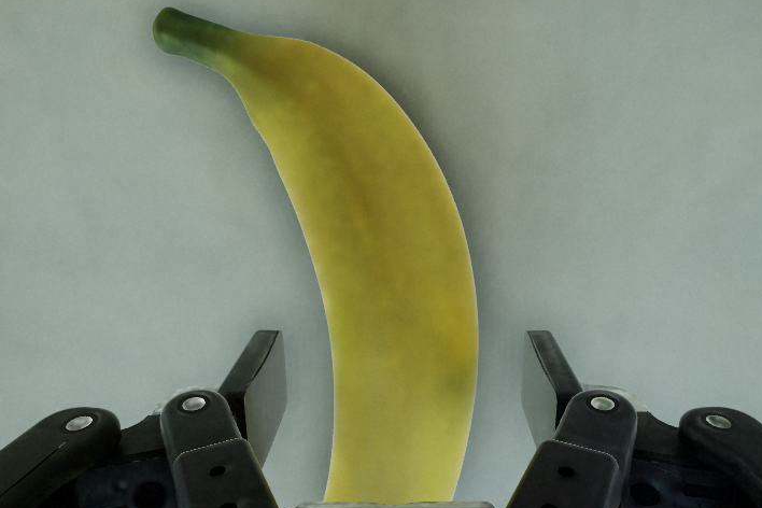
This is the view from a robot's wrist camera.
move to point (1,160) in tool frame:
11cm left, 5cm up, 2cm forward.
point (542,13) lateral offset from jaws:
4cm right.
